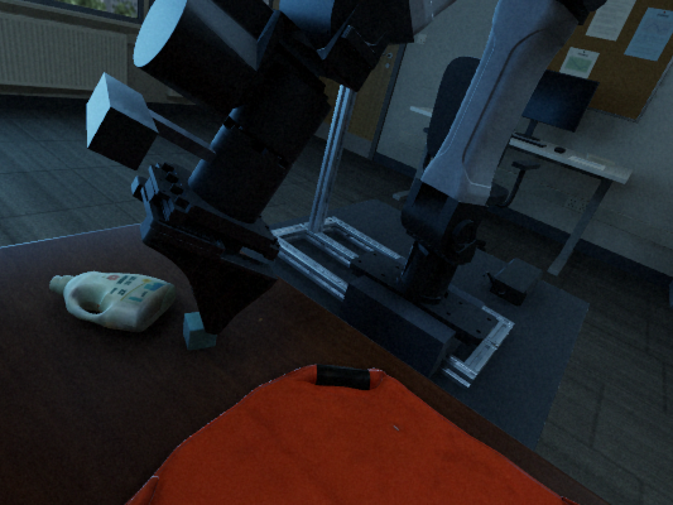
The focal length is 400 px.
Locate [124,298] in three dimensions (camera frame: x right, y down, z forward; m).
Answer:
(-0.177, 0.039, 0.336)

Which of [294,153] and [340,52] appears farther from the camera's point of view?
[294,153]

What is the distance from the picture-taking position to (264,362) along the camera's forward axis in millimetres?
352

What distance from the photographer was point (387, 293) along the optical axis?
51.5 cm

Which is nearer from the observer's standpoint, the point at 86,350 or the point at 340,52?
the point at 340,52

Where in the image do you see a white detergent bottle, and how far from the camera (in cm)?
(124, 302), 33.3 cm

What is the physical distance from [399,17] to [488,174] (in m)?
0.222

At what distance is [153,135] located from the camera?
217 mm

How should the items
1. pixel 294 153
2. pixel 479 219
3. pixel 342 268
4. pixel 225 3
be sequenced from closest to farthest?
pixel 225 3
pixel 294 153
pixel 479 219
pixel 342 268

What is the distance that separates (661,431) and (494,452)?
179.1 centimetres

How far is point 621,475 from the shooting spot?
52.34 inches

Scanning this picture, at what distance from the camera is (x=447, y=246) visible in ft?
1.482

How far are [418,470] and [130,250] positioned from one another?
36.9 cm

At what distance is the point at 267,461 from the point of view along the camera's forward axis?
0.269m

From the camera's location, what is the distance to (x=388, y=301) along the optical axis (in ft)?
1.640

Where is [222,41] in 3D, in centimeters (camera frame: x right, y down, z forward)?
(-6.2, -11.5, 21.8)

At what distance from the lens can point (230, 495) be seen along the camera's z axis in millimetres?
246

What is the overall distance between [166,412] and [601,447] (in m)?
1.660
